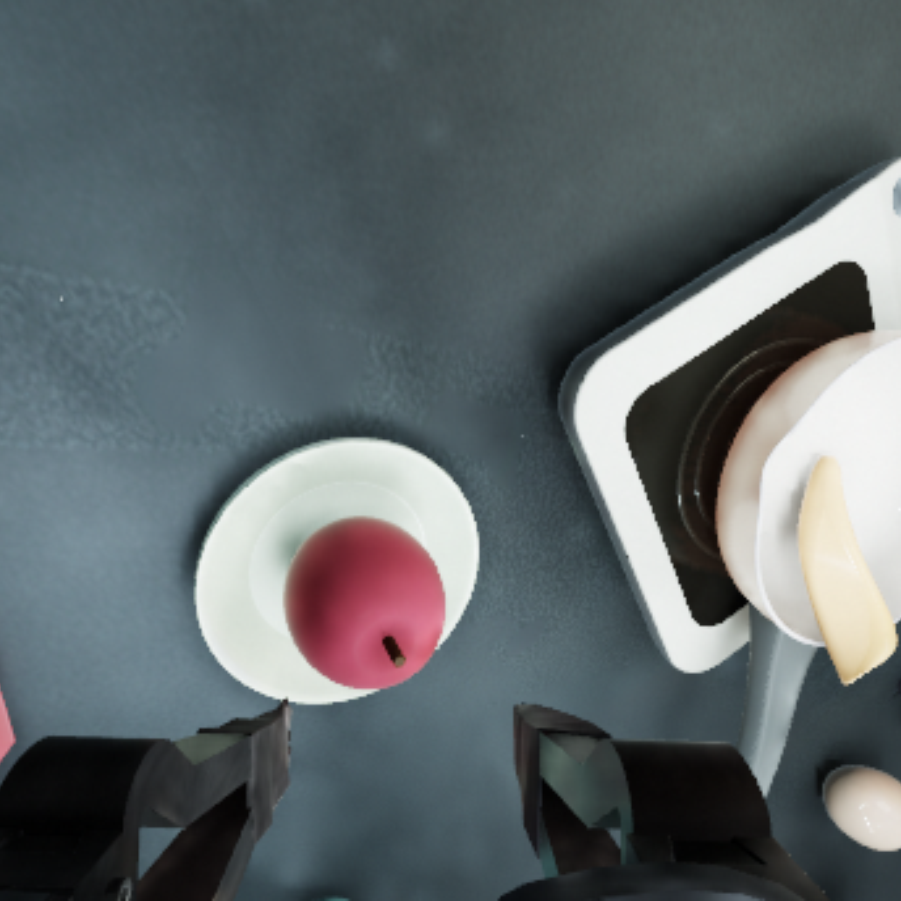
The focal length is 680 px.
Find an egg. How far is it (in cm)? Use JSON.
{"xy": [857, 805], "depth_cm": 36.6}
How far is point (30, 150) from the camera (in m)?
0.177
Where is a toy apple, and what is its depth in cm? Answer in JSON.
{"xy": [365, 603], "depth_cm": 18.9}
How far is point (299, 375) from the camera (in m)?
0.219
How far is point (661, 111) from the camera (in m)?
0.237
